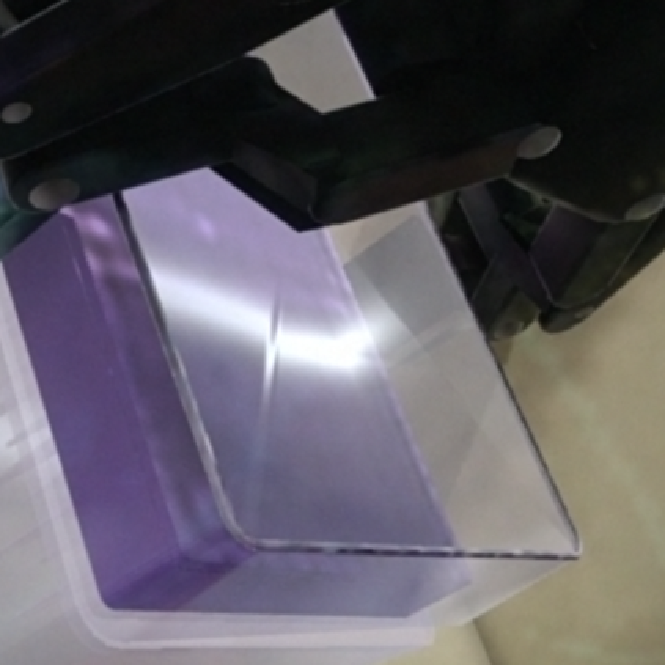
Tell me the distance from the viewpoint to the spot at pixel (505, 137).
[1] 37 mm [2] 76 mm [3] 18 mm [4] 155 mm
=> 4
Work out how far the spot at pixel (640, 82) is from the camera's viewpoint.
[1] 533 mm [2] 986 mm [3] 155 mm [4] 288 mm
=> 3
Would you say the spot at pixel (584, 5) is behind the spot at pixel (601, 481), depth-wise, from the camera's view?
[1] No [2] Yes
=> 1
